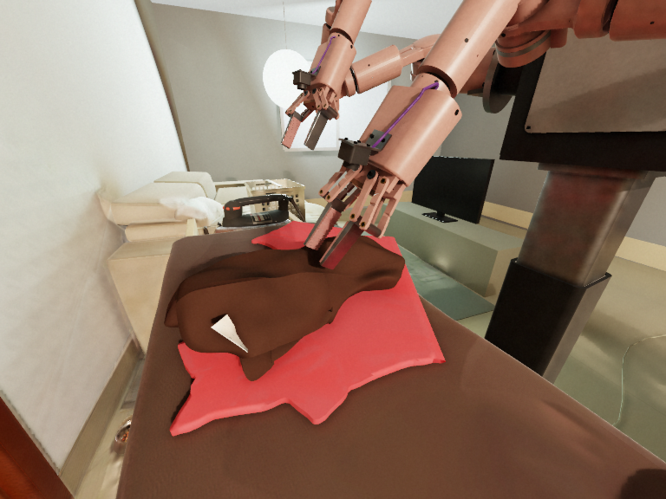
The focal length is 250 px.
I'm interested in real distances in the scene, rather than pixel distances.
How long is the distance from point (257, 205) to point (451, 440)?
1238mm

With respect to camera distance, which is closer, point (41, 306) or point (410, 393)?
point (410, 393)

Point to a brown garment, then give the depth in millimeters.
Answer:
[231,300], 228 millimeters

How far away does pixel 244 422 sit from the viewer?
206 mm

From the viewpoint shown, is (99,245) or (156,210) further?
(156,210)

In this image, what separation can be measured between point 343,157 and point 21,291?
1.16 m

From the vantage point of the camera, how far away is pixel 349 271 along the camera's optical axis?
1.108ft

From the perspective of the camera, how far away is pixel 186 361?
0.25 meters

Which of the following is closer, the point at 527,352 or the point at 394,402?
the point at 394,402

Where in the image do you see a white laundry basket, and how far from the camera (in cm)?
(251, 185), 162.7 cm

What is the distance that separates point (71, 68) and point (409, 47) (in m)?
1.59

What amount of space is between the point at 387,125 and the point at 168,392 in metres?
0.33

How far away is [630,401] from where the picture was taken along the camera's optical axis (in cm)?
120.4

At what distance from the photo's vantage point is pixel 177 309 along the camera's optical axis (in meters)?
0.23

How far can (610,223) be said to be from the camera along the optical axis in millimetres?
434

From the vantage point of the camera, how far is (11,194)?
79.8 centimetres

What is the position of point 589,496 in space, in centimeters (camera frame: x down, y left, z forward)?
(16.6, -17.2, 16.7)

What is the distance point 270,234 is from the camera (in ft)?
1.95

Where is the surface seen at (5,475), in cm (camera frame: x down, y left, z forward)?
(63.2, 91.5, 69.4)
